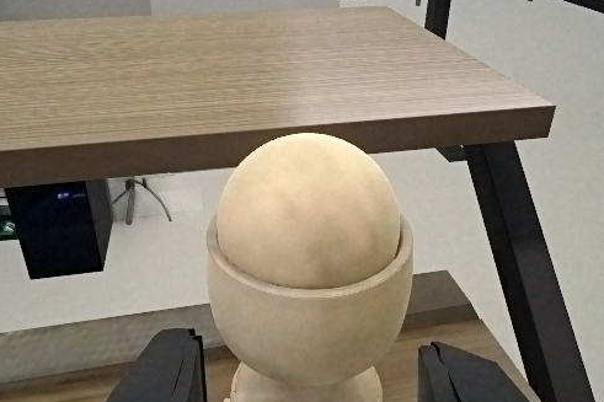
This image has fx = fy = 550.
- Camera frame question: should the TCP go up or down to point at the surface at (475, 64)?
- Up
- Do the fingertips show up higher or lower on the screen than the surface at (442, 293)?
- Lower
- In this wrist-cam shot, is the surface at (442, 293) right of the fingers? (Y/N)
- Y
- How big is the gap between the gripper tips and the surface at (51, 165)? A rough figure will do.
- 0.12 meters
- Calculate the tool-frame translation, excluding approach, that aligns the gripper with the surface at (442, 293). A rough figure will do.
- Right 0.09 meters / down 0.09 meters
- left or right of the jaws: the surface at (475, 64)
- Right
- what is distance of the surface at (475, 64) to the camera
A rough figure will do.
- 0.28 meters
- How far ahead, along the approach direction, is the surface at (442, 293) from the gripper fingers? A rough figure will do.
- 0.17 meters
